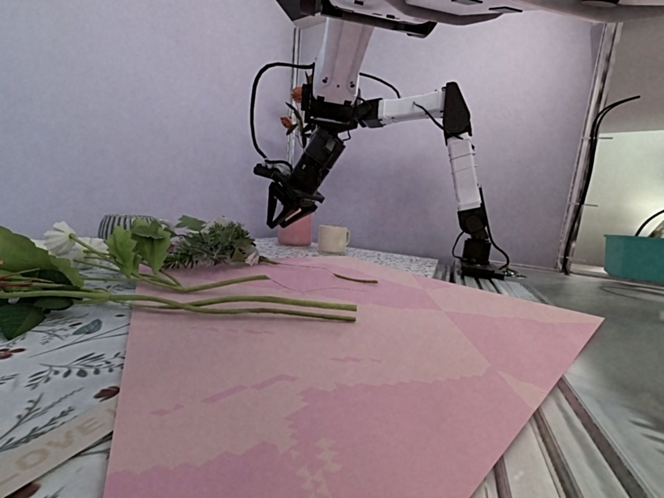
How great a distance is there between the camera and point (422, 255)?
3.087 ft

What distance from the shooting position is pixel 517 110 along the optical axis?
77.4 cm

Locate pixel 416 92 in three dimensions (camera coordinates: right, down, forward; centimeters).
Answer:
(31.0, -57.3, 89.9)

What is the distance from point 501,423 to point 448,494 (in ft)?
0.201

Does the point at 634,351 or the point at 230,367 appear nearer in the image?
the point at 230,367

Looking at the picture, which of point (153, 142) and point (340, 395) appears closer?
point (340, 395)

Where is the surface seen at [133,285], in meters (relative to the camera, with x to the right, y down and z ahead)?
(-0.277, 0.050, 0.343)

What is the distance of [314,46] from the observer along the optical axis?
1.069 meters

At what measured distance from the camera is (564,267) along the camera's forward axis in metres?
0.724

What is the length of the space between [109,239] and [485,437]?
44.4cm

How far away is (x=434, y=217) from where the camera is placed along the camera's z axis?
910 mm

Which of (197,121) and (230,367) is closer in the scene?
(230,367)

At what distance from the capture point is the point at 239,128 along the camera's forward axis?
0.888 meters

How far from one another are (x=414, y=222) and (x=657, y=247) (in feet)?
2.055

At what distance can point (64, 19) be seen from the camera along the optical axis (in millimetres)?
483

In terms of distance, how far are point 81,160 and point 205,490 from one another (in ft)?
2.349

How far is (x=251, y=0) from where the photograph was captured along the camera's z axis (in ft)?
2.826
